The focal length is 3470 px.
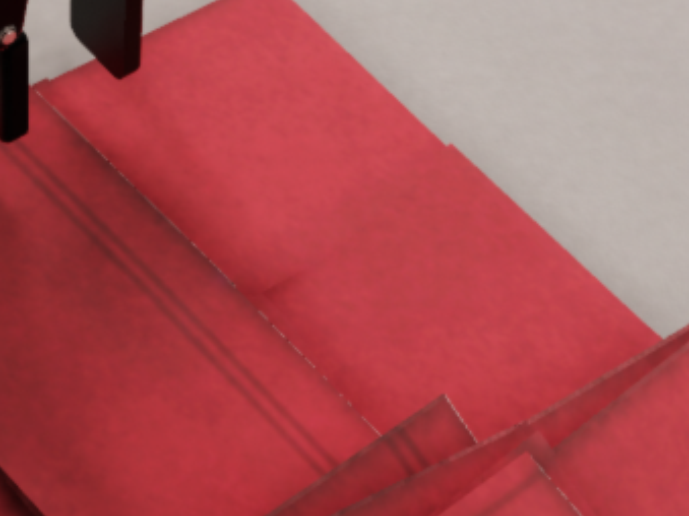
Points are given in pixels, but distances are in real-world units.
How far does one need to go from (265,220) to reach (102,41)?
2.34 inches

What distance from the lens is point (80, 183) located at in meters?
0.85

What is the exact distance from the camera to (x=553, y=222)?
0.88 meters

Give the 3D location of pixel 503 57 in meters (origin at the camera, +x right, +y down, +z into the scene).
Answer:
(0.042, -0.053, 0.913)

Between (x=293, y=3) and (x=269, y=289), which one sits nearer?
(x=269, y=289)

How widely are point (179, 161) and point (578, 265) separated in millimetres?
103

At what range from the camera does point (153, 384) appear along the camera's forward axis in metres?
0.82

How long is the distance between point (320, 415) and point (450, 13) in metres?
0.15

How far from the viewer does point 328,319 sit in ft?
2.77

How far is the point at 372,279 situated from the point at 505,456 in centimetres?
9.2

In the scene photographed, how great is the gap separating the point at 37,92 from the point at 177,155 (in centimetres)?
3.9

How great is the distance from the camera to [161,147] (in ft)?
2.86

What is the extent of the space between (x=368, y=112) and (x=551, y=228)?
56 mm

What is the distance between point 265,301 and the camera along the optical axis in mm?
844

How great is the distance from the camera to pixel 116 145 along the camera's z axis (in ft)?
2.85

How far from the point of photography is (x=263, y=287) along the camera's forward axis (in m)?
0.85

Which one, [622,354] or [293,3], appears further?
[293,3]

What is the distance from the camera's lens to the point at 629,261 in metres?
0.87

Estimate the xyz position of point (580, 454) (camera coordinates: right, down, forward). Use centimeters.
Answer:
(5.3, 4.4, 77.6)

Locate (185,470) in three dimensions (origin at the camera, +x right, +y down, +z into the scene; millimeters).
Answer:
(-37, 49, 806)
